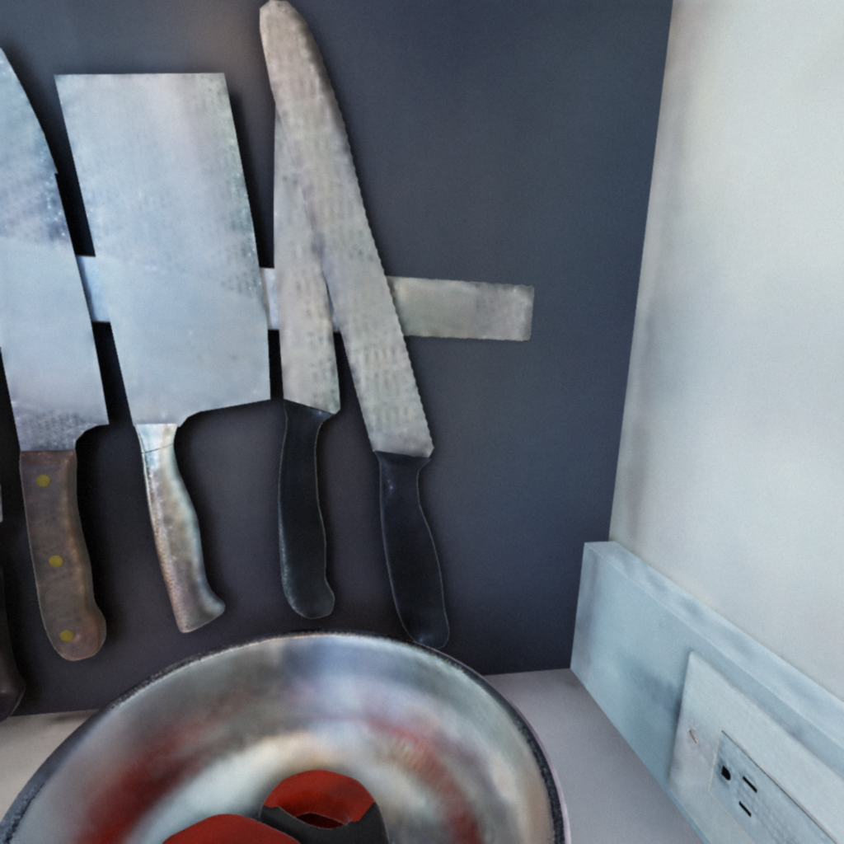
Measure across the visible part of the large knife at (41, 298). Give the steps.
Real size ≈ 30.6 cm
Edge pixels: (6, 56), (94, 655)
Apparent size = √((94 - 6)² + (655 - 56)²) = 605 px
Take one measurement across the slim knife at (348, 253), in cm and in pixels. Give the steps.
Real size ≈ 37.4 cm
Edge pixels: (288, 2), (443, 646)
Apparent size = √((443 - 288)² + (646 - 2)²) = 662 px
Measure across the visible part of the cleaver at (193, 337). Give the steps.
Real size ≈ 7.8 cm
Edge pixels: (117, 354), (266, 322)
Apparent size = √((266 - 117)² + (354 - 322)²) = 152 px
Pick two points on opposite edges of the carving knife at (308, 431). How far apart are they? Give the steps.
Real size ≈ 24.2 cm
Edge pixels: (304, 202), (312, 618)
Apparent size = √((312 - 304)² + (618 - 202)²) = 416 px
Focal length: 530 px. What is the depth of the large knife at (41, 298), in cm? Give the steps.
Depth = focal length · real size / apparent size = 530 · 30.6 / 605 = 26.8 cm
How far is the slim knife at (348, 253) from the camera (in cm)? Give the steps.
Depth = focal length · real size / apparent size = 530 · 37.4 / 662 = 29.9 cm
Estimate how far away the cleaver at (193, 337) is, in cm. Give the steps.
Depth = focal length · real size / apparent size = 530 · 7.8 / 152 = 27.2 cm
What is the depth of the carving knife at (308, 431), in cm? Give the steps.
Depth = focal length · real size / apparent size = 530 · 24.2 / 416 = 30.8 cm
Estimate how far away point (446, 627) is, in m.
0.344
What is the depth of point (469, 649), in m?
0.374
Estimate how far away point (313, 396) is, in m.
0.305
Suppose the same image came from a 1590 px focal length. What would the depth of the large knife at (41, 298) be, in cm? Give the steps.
Depth = focal length · real size / apparent size = 1590 · 30.6 / 605 = 80.4 cm
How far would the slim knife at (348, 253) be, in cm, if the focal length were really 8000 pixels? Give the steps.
Depth = focal length · real size / apparent size = 8000 · 37.4 / 662 = 452.0 cm
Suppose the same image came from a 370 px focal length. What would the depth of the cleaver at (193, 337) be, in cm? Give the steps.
Depth = focal length · real size / apparent size = 370 · 7.8 / 152 = 19.0 cm
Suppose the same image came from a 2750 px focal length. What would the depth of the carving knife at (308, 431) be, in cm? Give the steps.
Depth = focal length · real size / apparent size = 2750 · 24.2 / 416 = 160.0 cm
